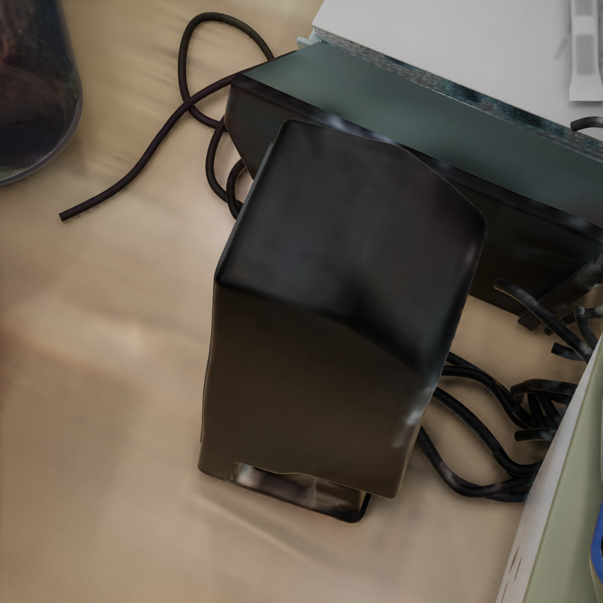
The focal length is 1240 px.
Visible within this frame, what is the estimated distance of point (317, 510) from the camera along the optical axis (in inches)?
17.42

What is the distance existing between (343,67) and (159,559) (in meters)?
0.192

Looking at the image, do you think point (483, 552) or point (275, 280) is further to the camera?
point (483, 552)

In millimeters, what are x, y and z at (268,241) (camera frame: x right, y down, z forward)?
(-8, -15, 311)

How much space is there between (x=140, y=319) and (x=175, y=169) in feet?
0.231

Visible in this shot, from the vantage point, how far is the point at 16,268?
494 millimetres

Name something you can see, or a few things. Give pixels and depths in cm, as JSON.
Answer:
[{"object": "black cable", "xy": [231, 201], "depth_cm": 49.7}, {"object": "black speaker", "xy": [291, 393], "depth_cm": 35.6}, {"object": "flat white strip", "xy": [580, 64], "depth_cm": 48.2}]

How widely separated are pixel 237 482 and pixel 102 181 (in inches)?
5.70

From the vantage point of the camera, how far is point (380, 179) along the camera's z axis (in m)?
0.317

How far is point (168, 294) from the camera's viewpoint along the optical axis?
48.8 centimetres

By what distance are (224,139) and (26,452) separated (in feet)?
0.508

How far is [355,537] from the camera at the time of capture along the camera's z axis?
1.449 feet

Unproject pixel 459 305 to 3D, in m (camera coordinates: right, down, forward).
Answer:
(0.042, 0.001, 0.328)

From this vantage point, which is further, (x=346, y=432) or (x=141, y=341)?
(x=141, y=341)

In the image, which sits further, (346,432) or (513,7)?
(513,7)

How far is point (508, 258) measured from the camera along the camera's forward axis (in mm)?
450

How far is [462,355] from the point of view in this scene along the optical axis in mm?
474

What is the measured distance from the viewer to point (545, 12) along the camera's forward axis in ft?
1.632
